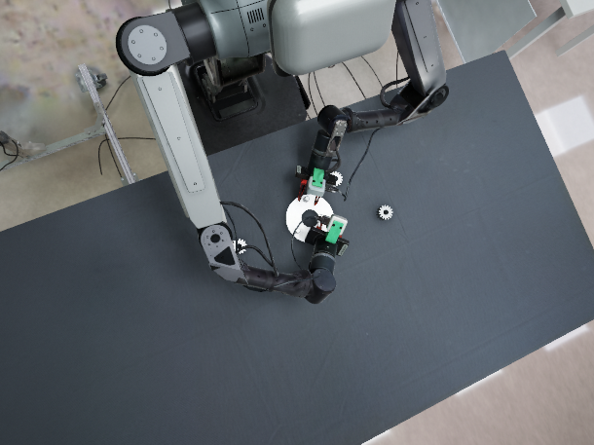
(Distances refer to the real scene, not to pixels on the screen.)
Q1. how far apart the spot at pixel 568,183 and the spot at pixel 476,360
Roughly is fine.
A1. About 166 centimeters

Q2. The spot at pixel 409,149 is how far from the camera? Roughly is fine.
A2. About 121 centimeters

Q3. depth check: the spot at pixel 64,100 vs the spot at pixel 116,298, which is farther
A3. The spot at pixel 64,100

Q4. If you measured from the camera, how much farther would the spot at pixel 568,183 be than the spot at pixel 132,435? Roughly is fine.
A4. About 128 centimeters

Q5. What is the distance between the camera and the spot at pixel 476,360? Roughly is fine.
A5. About 116 centimeters

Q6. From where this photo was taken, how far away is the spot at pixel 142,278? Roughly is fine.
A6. About 106 centimeters

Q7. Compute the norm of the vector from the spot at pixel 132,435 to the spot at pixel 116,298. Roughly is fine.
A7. About 34 centimeters

